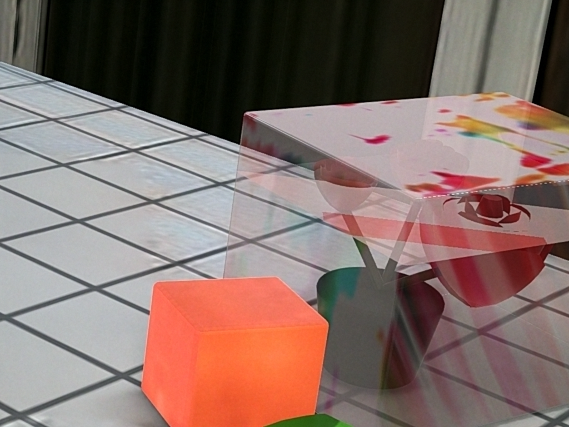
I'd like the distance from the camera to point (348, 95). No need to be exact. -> 103 centimeters
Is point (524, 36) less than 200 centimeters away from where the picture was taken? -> Yes
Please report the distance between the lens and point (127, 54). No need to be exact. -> 119 centimeters
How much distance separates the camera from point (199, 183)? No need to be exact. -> 57 centimeters
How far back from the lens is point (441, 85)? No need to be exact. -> 96 centimeters
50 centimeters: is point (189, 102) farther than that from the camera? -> Yes
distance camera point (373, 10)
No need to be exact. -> 100 centimeters
